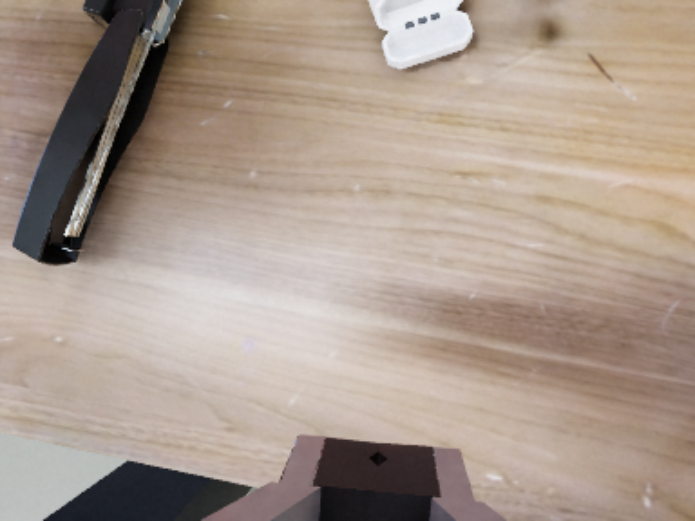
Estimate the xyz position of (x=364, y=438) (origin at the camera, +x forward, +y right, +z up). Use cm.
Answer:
(28.0, 1.1, -10.5)

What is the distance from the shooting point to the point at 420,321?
0.277 m

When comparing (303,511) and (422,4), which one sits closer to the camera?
(303,511)

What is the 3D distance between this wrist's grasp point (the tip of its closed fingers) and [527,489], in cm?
22.4

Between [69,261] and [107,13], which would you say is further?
[69,261]

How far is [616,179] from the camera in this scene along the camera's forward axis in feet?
0.871

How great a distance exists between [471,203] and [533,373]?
4.11 inches

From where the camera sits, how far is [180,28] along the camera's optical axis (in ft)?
0.973

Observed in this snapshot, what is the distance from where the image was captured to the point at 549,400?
26.8 cm

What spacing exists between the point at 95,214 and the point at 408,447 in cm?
28.1

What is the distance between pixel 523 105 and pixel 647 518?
0.245m

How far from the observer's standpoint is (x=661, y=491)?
26.0 cm

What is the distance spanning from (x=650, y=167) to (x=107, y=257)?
326mm

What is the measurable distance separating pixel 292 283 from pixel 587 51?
21.8 centimetres

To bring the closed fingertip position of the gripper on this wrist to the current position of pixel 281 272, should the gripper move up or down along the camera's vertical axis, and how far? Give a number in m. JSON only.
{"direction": "up", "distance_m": 0.033}

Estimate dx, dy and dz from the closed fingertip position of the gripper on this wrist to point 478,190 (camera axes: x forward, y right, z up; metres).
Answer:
(0.185, 0.071, 0.081)

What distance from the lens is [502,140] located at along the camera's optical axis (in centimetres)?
27.3

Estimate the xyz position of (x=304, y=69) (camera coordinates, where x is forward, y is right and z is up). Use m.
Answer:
(0.287, -0.025, 0.115)

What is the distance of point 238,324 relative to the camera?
11.40 inches

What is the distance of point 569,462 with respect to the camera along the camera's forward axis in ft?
0.874

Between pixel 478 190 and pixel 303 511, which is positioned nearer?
pixel 303 511

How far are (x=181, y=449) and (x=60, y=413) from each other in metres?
0.080

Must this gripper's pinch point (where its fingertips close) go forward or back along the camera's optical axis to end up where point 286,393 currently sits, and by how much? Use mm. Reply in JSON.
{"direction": "forward", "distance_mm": 196}

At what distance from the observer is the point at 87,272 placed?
0.301 m

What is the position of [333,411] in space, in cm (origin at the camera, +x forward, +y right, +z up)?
(28.2, -0.8, -8.9)
